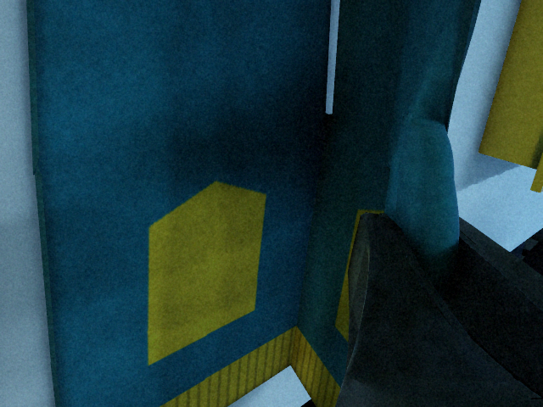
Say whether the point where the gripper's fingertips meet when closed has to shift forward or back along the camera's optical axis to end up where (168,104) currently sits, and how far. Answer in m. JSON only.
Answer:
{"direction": "forward", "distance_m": 0.052}

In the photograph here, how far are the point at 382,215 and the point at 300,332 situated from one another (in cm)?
19.0

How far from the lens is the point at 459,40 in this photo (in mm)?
108

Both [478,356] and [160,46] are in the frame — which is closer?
[478,356]

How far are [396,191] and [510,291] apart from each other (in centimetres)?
3.4

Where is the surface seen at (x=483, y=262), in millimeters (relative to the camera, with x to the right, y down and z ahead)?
(43, 12, 100)

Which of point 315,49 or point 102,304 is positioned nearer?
point 102,304

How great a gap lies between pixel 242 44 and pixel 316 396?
0.196 meters

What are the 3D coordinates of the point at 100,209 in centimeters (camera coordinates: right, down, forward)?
(-6.0, 0.2, 17.3)

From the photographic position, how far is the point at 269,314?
273 mm

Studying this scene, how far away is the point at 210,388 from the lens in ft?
0.849

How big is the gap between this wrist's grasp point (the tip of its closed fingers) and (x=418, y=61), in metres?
0.053

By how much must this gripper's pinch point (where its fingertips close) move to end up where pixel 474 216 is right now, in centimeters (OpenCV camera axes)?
(16.8, 0.3, 36.2)

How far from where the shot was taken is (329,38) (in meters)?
0.237

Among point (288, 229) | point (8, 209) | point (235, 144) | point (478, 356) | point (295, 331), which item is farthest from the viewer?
point (295, 331)

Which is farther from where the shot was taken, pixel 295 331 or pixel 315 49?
pixel 295 331

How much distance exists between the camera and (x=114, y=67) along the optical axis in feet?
0.520

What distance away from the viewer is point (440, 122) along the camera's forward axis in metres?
0.114

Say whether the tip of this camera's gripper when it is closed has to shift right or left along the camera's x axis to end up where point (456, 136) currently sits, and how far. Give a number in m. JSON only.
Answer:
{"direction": "right", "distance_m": 0.113}

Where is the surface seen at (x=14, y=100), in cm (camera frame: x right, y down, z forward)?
(-7.6, -3.0, 14.5)

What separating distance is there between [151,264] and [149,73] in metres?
0.076

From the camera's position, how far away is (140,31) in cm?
16.1

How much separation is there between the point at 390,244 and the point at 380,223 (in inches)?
0.41

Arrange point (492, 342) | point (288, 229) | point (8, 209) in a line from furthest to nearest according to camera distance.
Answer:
1. point (288, 229)
2. point (8, 209)
3. point (492, 342)

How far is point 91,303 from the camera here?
0.184m

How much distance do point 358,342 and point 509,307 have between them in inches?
1.50

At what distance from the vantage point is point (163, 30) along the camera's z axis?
16.6 cm
